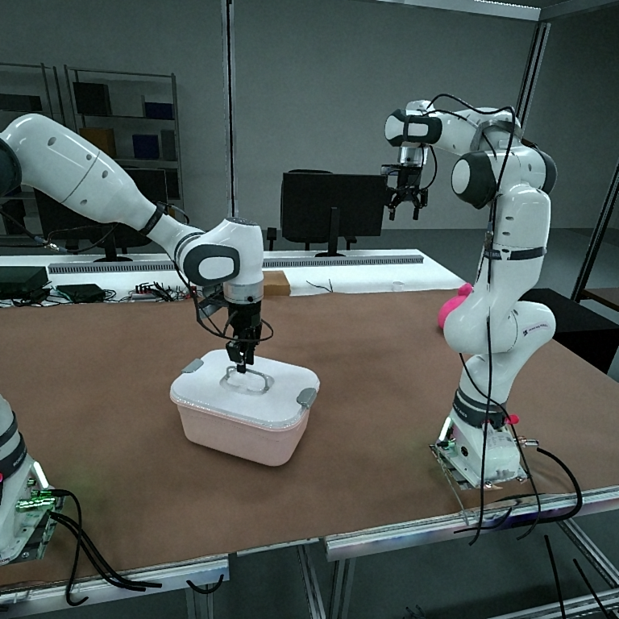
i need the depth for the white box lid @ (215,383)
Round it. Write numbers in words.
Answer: one hundred two centimetres
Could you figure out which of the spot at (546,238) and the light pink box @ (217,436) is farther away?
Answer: the light pink box @ (217,436)
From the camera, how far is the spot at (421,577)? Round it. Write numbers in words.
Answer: one hundred fifty-three centimetres
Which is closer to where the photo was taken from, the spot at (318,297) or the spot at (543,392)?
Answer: the spot at (543,392)
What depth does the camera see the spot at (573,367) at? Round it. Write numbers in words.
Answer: one hundred forty-eight centimetres
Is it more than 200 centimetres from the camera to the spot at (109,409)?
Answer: no
